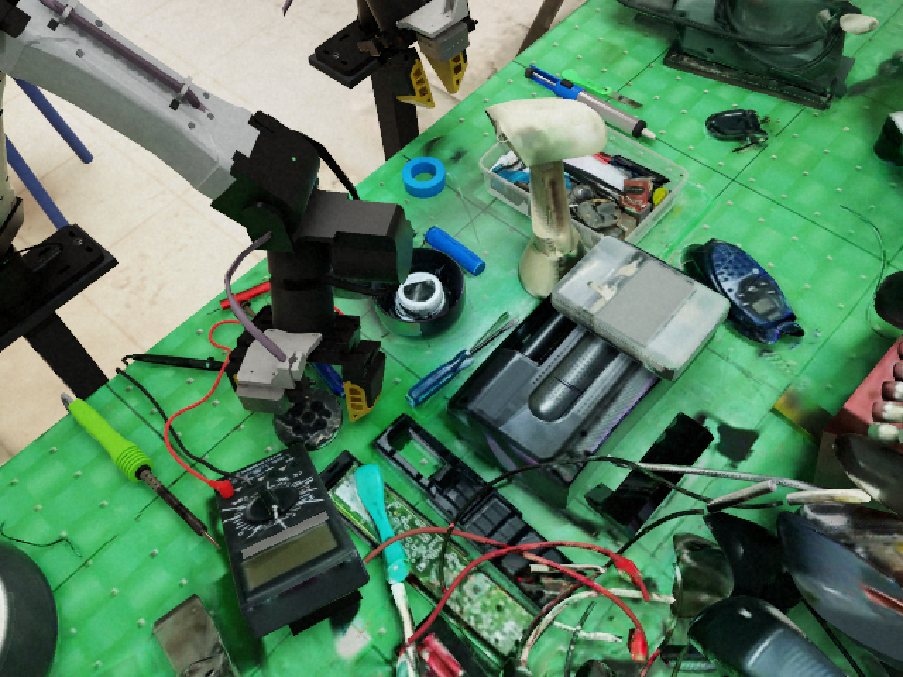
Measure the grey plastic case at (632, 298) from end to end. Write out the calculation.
Real size ≈ 14.0 cm
Edges: (577, 262), (703, 344)
Apparent size = √((703 - 577)² + (344 - 262)²) = 150 px
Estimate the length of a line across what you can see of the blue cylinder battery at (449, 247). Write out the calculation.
Real size ≈ 7.8 cm
Edges: (427, 231), (482, 271)
Apparent size = √((482 - 427)² + (271 - 231)²) = 68 px
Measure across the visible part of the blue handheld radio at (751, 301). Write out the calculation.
Real size ≈ 12.4 cm
Edges: (703, 244), (780, 336)
Apparent size = √((780 - 703)² + (336 - 244)²) = 120 px
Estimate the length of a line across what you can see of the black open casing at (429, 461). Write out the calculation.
Real size ≈ 4.8 cm
Edges: (410, 482), (445, 445)
Apparent size = √((445 - 410)² + (482 - 445)²) = 51 px
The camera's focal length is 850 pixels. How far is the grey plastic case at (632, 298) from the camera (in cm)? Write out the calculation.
Depth = focal length · real size / apparent size = 850 · 14.0 / 150 = 79.3 cm
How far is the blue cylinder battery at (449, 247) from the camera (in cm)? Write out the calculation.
Depth = focal length · real size / apparent size = 850 · 7.8 / 68 = 97.5 cm
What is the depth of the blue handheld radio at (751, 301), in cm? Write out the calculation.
Depth = focal length · real size / apparent size = 850 · 12.4 / 120 = 87.8 cm
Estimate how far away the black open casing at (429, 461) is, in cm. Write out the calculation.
Depth = focal length · real size / apparent size = 850 · 4.8 / 51 = 80.0 cm
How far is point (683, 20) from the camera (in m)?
1.028
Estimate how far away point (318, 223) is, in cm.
70.3
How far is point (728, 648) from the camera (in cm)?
64.1
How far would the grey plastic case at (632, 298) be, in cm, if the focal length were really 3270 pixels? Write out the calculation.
Depth = focal length · real size / apparent size = 3270 · 14.0 / 150 = 305.2 cm
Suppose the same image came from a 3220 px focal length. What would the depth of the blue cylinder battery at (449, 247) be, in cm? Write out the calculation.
Depth = focal length · real size / apparent size = 3220 · 7.8 / 68 = 369.4 cm
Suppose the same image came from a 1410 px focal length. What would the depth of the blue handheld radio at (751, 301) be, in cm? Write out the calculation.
Depth = focal length · real size / apparent size = 1410 · 12.4 / 120 = 145.7 cm
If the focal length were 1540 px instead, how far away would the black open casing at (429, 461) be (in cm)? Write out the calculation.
Depth = focal length · real size / apparent size = 1540 · 4.8 / 51 = 144.9 cm
